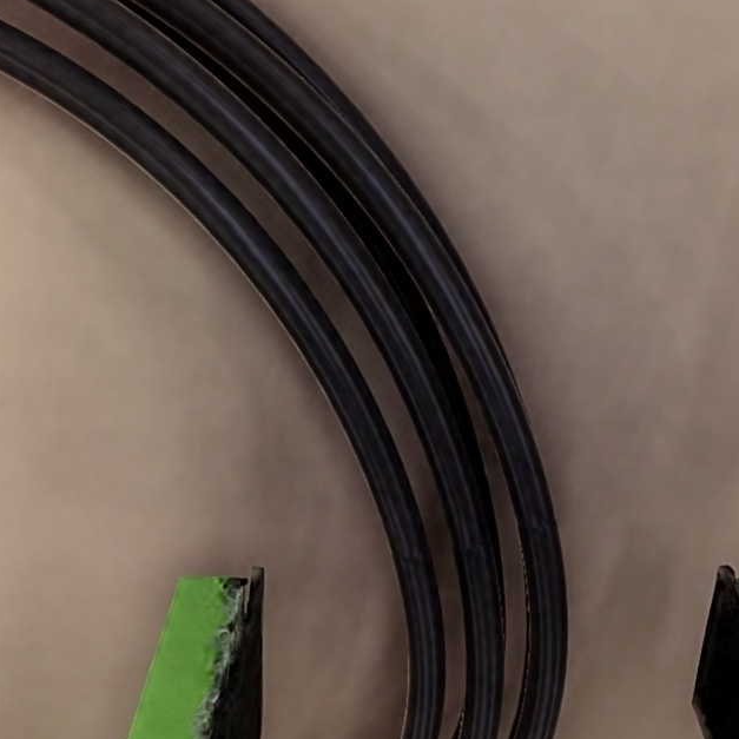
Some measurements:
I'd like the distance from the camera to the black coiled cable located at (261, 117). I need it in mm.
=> 92
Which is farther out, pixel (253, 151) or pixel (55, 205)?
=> pixel (55, 205)
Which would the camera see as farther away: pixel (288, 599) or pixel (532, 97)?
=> pixel (288, 599)
